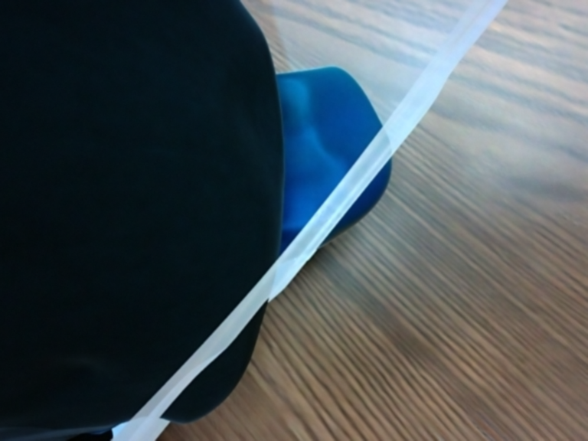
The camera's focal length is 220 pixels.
Prompt: Please tell me the depth of pixel (514, 114) as seen from the camera. [meters] Digits only.
Response: 0.10

Prompt: Please tell me the depth of pixel (364, 342) as seen from the camera. [meters] Digits only.
Response: 0.11

Prompt: Please tell me the depth of pixel (339, 250) as seen from the camera. [meters] Digits only.
Response: 0.12

Prompt: Please tell me the depth of pixel (319, 435) as seen from the camera. [meters] Digits only.
Response: 0.12

Prompt: Please tell me the depth of pixel (305, 353) as seen from the camera. [meters] Digits only.
Response: 0.12

Prompt: Please tell me the depth of pixel (432, 390) as seen from the camera. [meters] Digits only.
Response: 0.10

